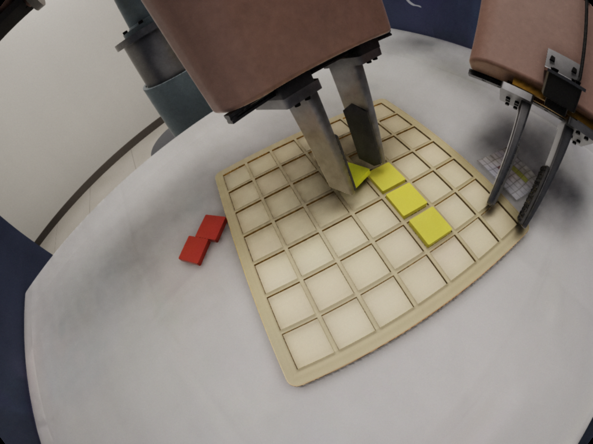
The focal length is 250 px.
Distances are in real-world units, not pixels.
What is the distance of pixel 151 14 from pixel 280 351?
210 mm

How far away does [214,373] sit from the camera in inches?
6.18

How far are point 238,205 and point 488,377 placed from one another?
0.248 meters

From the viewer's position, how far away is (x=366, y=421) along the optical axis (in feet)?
0.390

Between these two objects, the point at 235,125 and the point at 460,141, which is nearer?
the point at 460,141

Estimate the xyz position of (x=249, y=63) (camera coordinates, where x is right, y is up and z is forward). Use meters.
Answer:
(-0.021, 0.070, 0.095)

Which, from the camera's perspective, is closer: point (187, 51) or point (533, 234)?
point (187, 51)

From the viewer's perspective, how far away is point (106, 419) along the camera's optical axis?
0.459 ft

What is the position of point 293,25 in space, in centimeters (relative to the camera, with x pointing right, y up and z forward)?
(-0.1, 9.6, 9.7)

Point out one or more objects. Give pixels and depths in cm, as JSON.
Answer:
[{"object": "yellow tile", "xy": [429, 232], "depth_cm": 16.8}, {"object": "red tile", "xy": [206, 230], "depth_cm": 22.6}]

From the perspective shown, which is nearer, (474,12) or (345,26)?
(345,26)

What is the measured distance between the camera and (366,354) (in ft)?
0.469

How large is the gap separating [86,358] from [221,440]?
0.610 ft

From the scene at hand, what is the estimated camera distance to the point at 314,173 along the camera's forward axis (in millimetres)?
231

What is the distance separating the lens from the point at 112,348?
18.2 cm

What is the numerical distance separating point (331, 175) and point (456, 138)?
0.523 ft

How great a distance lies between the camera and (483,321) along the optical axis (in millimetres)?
131

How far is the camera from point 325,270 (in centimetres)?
17.8
